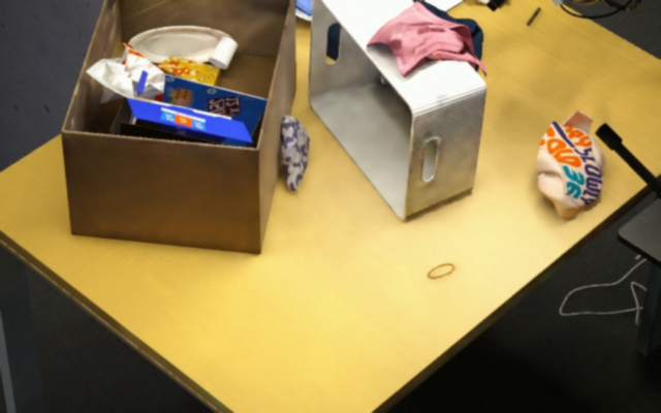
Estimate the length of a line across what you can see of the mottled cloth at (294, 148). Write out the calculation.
True size ≈ 13.9 cm
Endpoints: (294, 117), (294, 189)
Size in the image = 189 - 117 = 72 px
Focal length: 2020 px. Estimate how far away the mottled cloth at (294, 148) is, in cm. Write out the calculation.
Distance = focal length * true size / size in the image = 2020 * 13.9 / 72 = 390.0 cm
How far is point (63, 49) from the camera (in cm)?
425.7
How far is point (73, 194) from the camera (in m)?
3.674
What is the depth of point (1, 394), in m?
4.428
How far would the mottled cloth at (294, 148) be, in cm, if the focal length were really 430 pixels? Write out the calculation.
Distance = focal length * true size / size in the image = 430 * 13.9 / 72 = 83.0 cm
